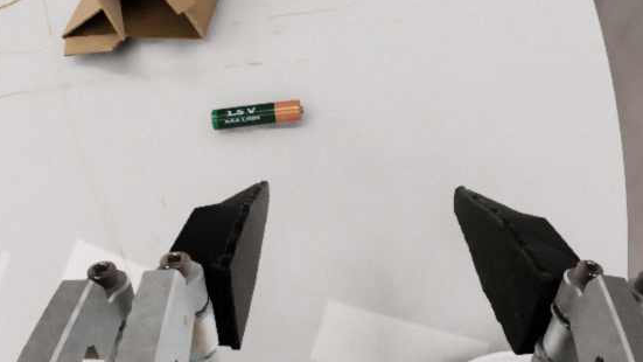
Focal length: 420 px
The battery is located 7.9 centimeters from the end effector's fingertips.
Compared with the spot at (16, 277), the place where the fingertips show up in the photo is higher.
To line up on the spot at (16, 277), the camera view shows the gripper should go down.
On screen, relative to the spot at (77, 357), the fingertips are higher.
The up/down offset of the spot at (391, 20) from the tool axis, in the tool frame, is 5.7 centimeters up.
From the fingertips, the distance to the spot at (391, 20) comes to 14.4 centimeters.
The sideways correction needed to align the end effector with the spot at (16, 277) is 17.1 centimeters left.
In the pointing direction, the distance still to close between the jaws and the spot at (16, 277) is 1.9 centimeters.
